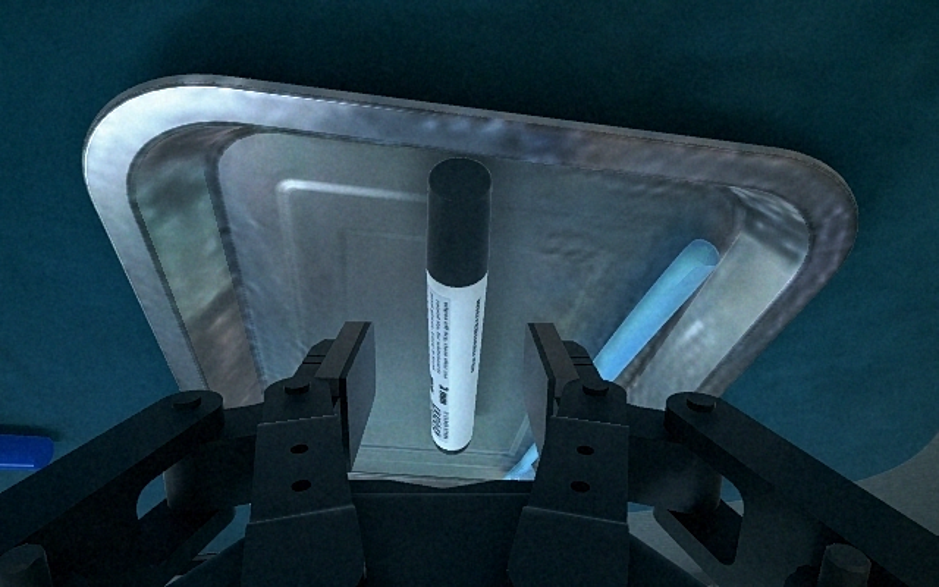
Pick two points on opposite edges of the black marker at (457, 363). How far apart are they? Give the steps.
True size ≈ 1.6 cm
Opposite edges: (430, 363), (477, 363)
Size in pixels = 477 − 430 = 47 px
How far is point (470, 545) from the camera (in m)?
0.08
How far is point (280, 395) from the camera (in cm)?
11.3
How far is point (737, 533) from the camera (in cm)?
10.7
